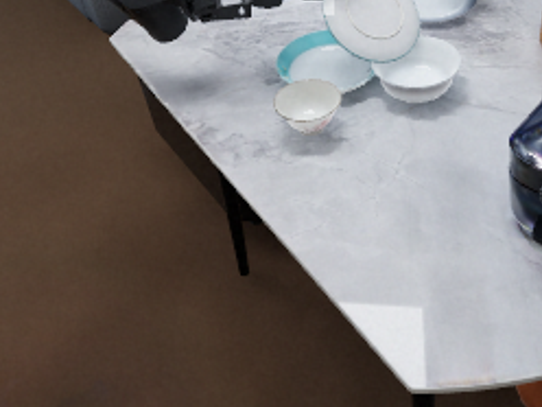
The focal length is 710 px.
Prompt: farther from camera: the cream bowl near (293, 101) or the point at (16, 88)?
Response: point at (16, 88)

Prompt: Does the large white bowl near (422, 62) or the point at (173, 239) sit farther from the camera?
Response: point at (173, 239)

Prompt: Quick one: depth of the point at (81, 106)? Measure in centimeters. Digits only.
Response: 268

